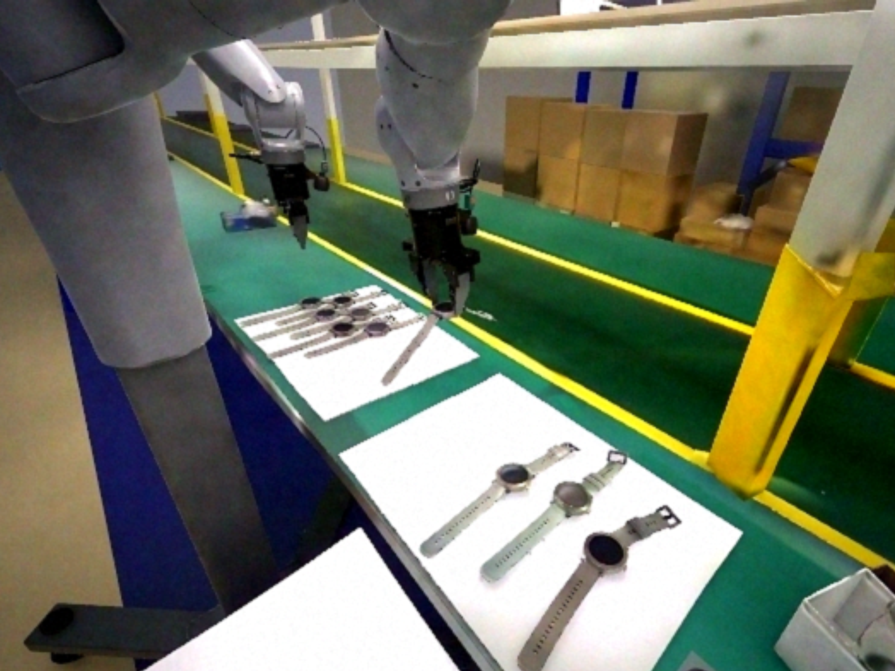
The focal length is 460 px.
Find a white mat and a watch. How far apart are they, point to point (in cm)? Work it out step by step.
White mat: at (511, 424), depth: about 68.9 cm
Watch: at (439, 309), depth: about 68.1 cm
Difference across the image: about 20.1 cm
Depth difference = 68.9 - 68.1 = 0.8 cm
Straight-line distance = sqrt(difference across the image^2 + depth difference^2) = sqrt(20.1^2 + 0.8^2) = 20.1 cm
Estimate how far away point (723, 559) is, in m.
0.502
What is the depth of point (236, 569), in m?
0.795
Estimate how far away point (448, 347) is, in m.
0.879
